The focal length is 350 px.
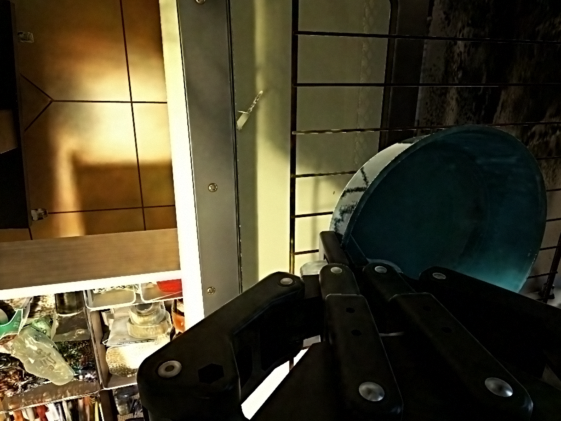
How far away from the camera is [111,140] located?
115.1 centimetres

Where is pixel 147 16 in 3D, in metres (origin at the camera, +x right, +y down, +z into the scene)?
(-0.409, -0.595, 1.073)

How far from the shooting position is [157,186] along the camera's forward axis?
1.24 m

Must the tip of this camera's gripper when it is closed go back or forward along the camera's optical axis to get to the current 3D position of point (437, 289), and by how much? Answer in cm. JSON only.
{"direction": "back", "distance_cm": 5.5}

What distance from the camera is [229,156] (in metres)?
0.27

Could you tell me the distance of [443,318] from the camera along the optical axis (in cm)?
9.0

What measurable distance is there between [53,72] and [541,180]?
1259 mm

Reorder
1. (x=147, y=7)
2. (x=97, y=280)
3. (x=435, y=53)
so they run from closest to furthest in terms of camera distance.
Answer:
(x=435, y=53), (x=97, y=280), (x=147, y=7)

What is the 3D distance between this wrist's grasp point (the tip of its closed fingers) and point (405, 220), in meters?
0.06

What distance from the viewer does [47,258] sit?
0.47 meters

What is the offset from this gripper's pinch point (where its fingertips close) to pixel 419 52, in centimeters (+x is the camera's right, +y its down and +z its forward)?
(8.9, -14.8, 11.7)

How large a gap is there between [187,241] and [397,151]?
10.29 inches

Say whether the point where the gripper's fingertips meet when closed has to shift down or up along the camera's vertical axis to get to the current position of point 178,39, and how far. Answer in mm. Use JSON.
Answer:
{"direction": "up", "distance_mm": 167}

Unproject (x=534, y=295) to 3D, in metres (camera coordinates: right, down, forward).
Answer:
(0.309, 0.104, 0.427)

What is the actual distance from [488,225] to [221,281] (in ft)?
0.69

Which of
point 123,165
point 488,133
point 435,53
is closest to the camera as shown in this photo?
point 488,133

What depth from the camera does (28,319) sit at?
1.616 feet

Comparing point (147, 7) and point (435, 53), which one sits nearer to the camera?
point (435, 53)

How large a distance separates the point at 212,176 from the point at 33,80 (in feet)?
3.57

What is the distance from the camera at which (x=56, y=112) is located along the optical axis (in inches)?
42.70

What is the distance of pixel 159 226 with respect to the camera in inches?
50.56

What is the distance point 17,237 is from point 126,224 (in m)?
0.34

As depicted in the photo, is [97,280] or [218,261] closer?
[218,261]

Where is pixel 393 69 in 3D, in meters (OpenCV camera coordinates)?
(0.092, -0.115, 0.286)

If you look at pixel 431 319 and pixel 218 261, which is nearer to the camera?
pixel 431 319

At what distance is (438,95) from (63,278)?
45.0 centimetres

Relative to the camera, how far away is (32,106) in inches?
41.76
